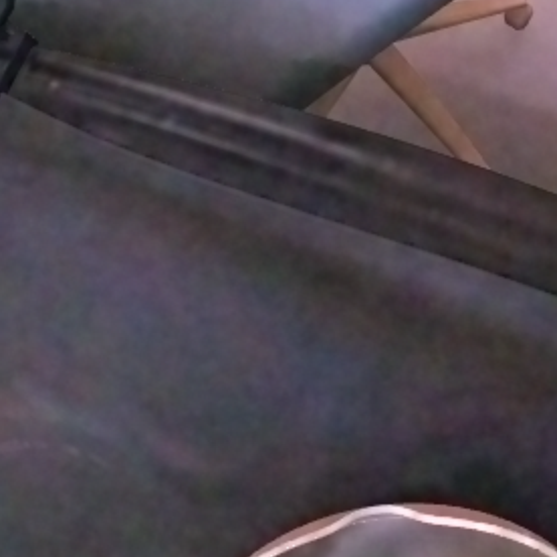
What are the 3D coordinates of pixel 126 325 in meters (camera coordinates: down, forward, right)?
(0.014, 0.163, -0.045)

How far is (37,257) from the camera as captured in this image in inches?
6.79

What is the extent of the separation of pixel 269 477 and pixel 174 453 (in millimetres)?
28

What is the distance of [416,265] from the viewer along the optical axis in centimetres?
14.8

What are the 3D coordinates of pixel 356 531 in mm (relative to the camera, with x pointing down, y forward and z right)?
(64, 133, 19)

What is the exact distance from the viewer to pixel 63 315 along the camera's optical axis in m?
0.167

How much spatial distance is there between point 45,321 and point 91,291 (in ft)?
0.064

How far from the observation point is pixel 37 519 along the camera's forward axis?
160mm

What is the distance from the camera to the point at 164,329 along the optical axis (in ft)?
0.526

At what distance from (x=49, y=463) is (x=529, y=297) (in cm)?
14.9

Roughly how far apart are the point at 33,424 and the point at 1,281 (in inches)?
1.92

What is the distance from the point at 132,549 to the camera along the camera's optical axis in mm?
153

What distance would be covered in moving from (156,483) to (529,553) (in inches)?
4.08

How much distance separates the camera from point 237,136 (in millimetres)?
166

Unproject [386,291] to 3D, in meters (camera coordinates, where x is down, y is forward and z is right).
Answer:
(0.004, 0.150, 0.029)

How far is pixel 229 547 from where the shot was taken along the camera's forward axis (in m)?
0.148

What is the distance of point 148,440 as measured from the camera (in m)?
0.156
